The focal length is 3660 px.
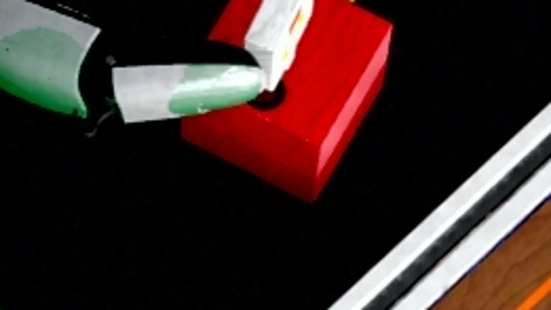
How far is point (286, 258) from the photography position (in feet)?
4.425

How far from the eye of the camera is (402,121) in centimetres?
137.3

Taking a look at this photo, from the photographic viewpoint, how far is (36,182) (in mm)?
1357

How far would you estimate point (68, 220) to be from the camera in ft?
4.433

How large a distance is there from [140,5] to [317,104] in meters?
0.106

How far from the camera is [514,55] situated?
1.386 m

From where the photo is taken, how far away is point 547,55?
1.386 metres

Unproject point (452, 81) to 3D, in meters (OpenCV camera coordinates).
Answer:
(0.067, -0.028, 1.380)

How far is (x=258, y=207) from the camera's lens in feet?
4.450

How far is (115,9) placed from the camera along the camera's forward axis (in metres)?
1.386

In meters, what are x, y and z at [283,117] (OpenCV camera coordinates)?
(0.003, -0.014, 1.312)
